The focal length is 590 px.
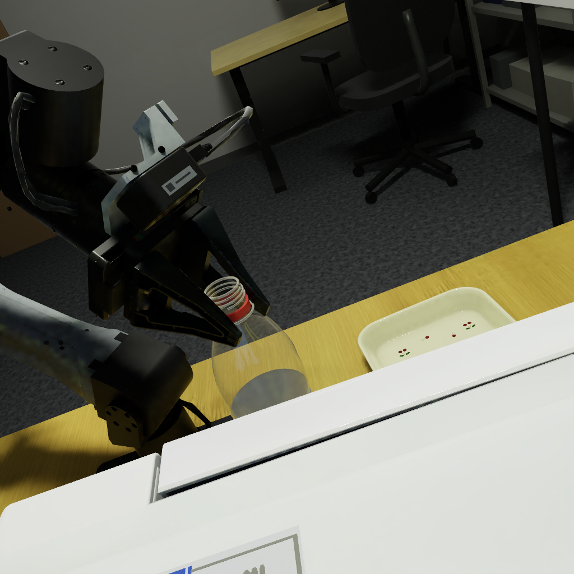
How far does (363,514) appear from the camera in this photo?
0.19 metres

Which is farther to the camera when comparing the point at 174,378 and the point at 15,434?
the point at 15,434

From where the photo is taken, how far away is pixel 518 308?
63.9 centimetres

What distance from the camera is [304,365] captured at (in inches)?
27.18

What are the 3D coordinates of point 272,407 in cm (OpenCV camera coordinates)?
(-0.6, 5.2, 25.7)

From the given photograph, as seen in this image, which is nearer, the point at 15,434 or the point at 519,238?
the point at 15,434

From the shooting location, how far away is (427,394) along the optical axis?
9.06 inches

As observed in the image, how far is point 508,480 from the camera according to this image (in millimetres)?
183

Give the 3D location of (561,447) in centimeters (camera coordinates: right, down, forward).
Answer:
(8.7, 5.1, 18.6)

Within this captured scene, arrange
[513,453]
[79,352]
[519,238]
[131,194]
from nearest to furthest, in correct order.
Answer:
1. [513,453]
2. [131,194]
3. [79,352]
4. [519,238]

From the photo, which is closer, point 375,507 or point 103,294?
point 375,507

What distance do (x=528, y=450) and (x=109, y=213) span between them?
276 millimetres

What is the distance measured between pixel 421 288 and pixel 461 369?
0.51 m

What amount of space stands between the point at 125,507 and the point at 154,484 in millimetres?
15

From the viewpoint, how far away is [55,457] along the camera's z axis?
0.71 metres

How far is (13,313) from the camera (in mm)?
573

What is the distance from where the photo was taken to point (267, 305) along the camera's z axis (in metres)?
0.41

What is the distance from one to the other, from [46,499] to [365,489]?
0.15m

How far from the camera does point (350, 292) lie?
2185 mm

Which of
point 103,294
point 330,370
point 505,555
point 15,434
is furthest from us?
point 15,434

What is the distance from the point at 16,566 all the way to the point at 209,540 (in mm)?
84

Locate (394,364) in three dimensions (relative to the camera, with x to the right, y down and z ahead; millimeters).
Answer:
(46, 33, 252)
